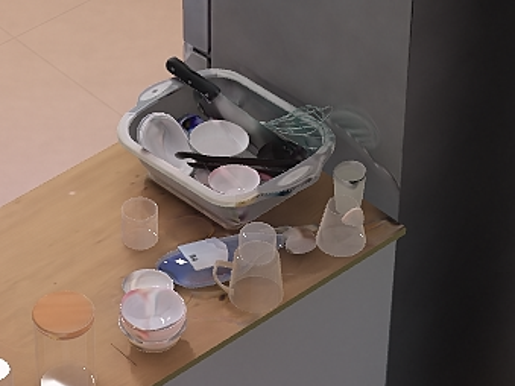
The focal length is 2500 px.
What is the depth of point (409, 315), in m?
4.673
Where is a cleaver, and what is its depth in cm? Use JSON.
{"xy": [204, 85], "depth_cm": 450.7}
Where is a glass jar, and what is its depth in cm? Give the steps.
Location: (67, 356)
Edges: (35, 363), (95, 361)
Apparent span = sqrt((95 - 35)**2 + (363 - 361)**2) = 60 px
Physical span ~ 9.8 cm
Distance = focal length * physical span / apparent span = 2500 * 9.8 / 60 = 408.3 cm
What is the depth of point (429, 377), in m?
4.851
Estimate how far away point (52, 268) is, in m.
4.343
